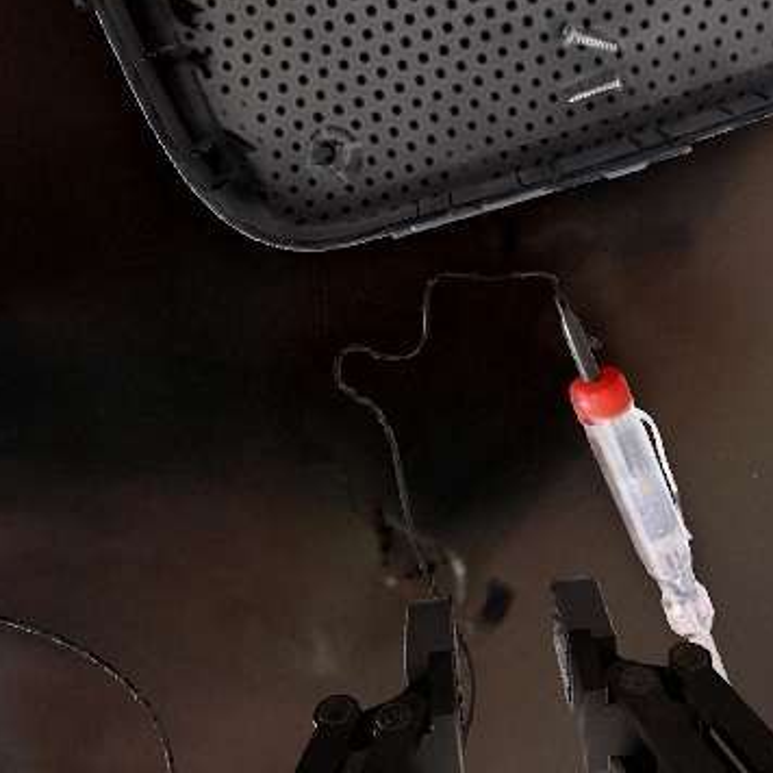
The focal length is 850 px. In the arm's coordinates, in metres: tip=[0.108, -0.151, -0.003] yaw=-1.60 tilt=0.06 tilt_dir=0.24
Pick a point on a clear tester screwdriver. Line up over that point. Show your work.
Clear tester screwdriver: pixel (609, 409)
Spot straight below the gripper: (487, 486)
Offset right in the image ~ 0.030 m
Offset up in the image ~ 0.024 m
Image right, in the arm's axes = (cos(yaw), sin(yaw)) = (cos(-1.60), sin(-1.60)) = (-0.029, -1.000)
Image up, in the arm's axes = (-sin(yaw), cos(yaw)) = (1.000, -0.029)
Move = offset right * image right + offset up * image up = 0.030 * (-0.029, -1.000) + 0.024 * (1.000, -0.029) = (0.023, -0.031) m
New position = tip + move = (0.108, -0.151) + (0.023, -0.031) = (0.131, -0.182) m
Length of the move = sqrt(0.023**2 + (-0.031)**2) = 0.039 m
Lined up to begin with (within 0.02 m)? 0.039 >= 0.02, so no
